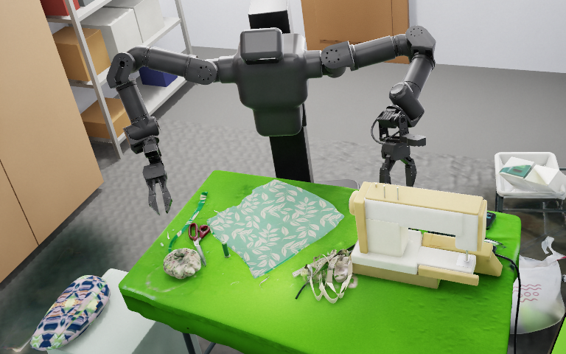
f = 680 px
### The spot at pixel (x=533, y=273) is how far from the camera? Answer in a sentence.
It's 2.86 m away.

### Distance from the red-handled scissors at (x=203, y=233) to the spot at pixel (x=432, y=147)? Tell me briefly.
Looks like 2.00 m.

### need distance the spot at pixel (x=467, y=175) to the cream floral pincushion at (x=178, y=264)
Tell me briefly.
Around 2.05 m.

### So how far away from us is the cream measuring tape at (x=342, y=274) in this picture? Tell me briefly.
About 2.16 m from the camera.

### Checking: how far is the green leaf-print fabric at (x=267, y=217) from my camera right now? Answer in a sentence.
That's 2.48 m.

### Which is closest to the camera between the spot at pixel (x=283, y=164) and the red-handled scissors at (x=203, y=233)? Answer in a sentence.
I'd say the red-handled scissors at (x=203, y=233).

